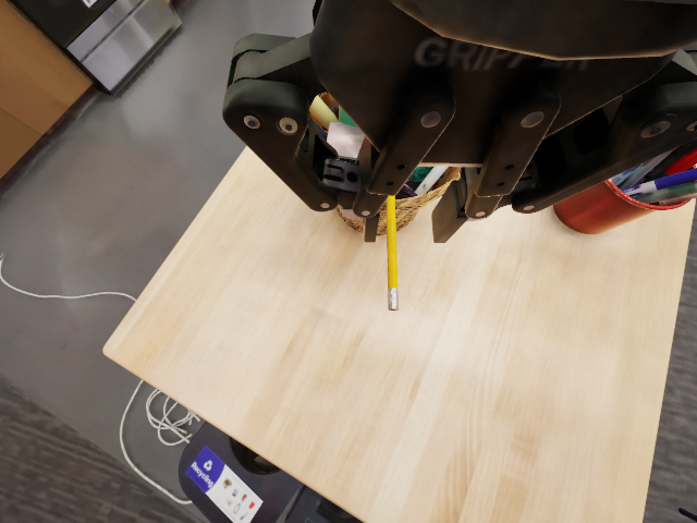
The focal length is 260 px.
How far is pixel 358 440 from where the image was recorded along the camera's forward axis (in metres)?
0.28

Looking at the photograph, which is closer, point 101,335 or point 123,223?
point 101,335

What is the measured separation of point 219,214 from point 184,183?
1506 millimetres

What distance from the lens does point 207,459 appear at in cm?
67.3

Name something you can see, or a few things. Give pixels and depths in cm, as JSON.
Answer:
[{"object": "yellow pencil", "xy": [390, 228], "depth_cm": 20.6}]

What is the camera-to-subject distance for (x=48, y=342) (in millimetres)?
1325

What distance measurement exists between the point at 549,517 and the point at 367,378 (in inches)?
8.43

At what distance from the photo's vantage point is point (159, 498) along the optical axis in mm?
1113

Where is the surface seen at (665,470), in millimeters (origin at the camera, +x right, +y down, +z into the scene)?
(1305, 857, 1070)

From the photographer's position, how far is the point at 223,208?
0.36 meters

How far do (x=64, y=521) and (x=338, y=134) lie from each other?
75.37 inches

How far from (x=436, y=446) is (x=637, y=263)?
330 millimetres

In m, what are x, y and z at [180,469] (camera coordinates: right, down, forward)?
(-0.433, 0.534, 0.670)

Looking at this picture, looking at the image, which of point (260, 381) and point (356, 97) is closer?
point (356, 97)

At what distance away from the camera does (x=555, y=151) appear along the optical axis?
4.27 inches

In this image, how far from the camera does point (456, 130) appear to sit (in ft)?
0.25

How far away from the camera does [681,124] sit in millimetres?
70

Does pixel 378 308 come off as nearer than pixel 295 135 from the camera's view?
No
